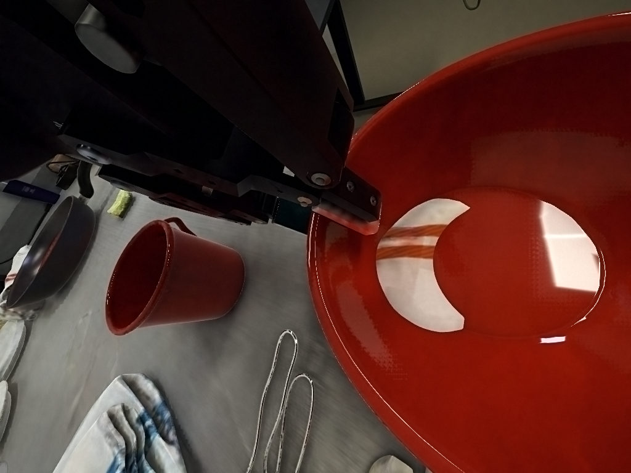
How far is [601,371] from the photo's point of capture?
0.229 ft

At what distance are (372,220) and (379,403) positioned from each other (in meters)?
0.068

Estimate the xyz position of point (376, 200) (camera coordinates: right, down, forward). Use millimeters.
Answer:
(27, -16, 83)

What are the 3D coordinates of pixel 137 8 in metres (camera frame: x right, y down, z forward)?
(-0.022, -0.028, 0.023)

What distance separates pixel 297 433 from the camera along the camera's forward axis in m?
0.133

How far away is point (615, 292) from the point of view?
79 millimetres

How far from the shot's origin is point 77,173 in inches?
19.80

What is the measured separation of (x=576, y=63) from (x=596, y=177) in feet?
0.168

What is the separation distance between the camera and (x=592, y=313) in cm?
8.1

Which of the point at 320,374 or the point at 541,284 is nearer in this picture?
the point at 541,284

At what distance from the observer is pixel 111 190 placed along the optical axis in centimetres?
57.0

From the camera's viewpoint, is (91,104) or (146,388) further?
(146,388)

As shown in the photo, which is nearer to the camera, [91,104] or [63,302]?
[91,104]

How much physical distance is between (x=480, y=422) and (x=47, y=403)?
634mm

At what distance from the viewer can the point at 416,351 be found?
0.299 feet

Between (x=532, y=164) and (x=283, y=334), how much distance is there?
185mm

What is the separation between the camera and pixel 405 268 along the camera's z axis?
114mm

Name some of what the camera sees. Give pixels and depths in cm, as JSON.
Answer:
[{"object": "dark blue flask", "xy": [5, 186], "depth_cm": 89.2}, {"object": "red mug", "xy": [157, 281], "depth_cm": 19.5}, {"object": "black frying pan", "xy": [31, 291], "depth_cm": 42.2}]
